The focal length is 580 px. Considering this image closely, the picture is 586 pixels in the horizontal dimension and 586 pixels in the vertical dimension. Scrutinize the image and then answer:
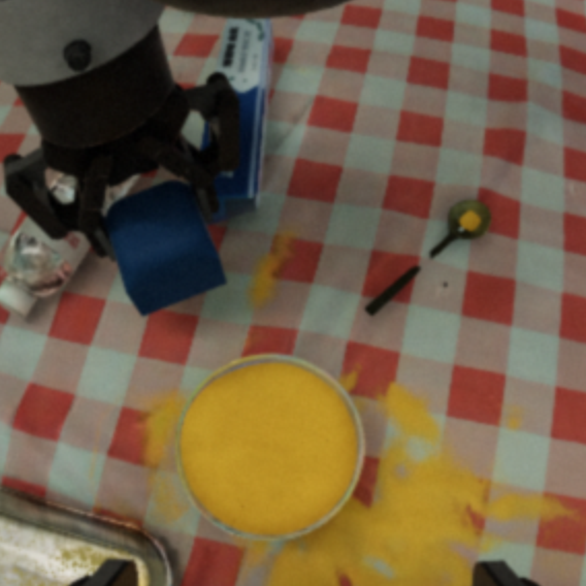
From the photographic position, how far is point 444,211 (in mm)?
462

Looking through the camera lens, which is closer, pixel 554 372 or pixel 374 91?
pixel 554 372

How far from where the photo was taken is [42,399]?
0.403 metres

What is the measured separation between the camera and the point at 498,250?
0.445 meters

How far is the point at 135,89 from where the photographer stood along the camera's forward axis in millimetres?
249

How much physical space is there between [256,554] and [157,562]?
0.066m

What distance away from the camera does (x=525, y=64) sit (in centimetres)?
54.0

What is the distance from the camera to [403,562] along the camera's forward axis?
345mm

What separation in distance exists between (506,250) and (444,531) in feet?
0.741

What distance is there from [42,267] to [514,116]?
0.428 m

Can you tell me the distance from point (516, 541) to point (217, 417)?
0.219 m

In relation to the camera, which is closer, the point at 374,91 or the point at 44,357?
the point at 44,357

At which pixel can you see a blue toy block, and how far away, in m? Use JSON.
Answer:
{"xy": [186, 256], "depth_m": 0.342}

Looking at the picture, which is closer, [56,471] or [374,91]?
[56,471]

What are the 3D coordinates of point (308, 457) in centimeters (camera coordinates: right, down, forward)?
(0.9, 9.9, 34.0)

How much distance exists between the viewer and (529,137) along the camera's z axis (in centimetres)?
49.1

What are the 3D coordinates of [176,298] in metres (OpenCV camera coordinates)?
(-0.076, 0.003, 0.376)

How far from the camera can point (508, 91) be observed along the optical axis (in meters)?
0.519
